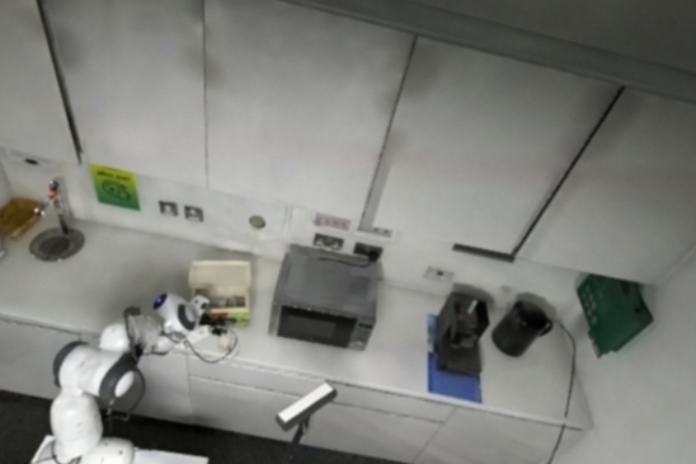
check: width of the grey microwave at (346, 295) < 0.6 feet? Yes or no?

no

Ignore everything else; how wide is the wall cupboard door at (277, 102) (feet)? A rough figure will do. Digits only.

2

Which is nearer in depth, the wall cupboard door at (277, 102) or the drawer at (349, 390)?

wall cupboard door

